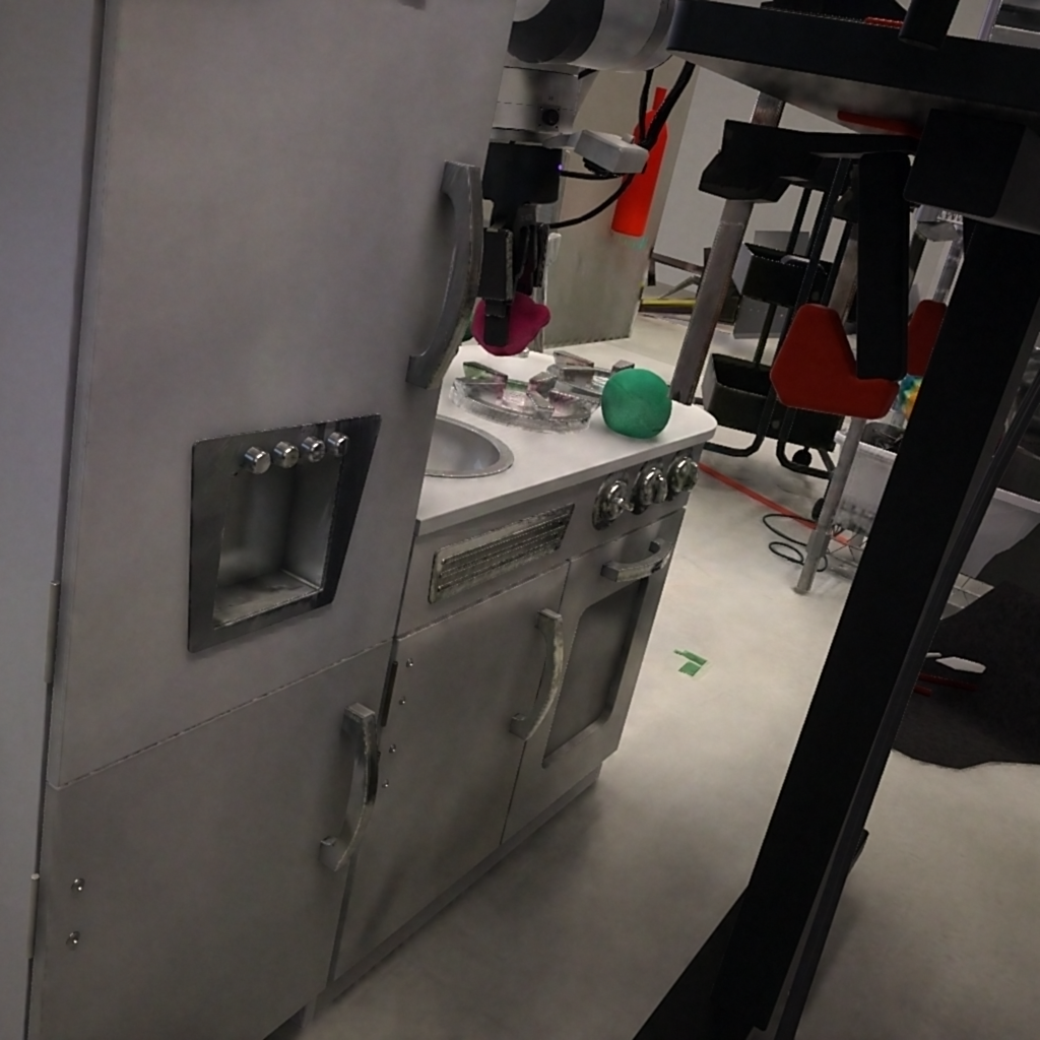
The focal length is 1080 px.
Looking at the picture, what's the actual width of the green ball? Give it in inches. -> 2.5 inches.
Depth check: which is nearer the camera, the green ball or the toy freezer door near 153,874? -> The toy freezer door.
Give the depth of the toy fridge door near 348,312 relative to the camera. Give it in inches. -> 21.8 inches.
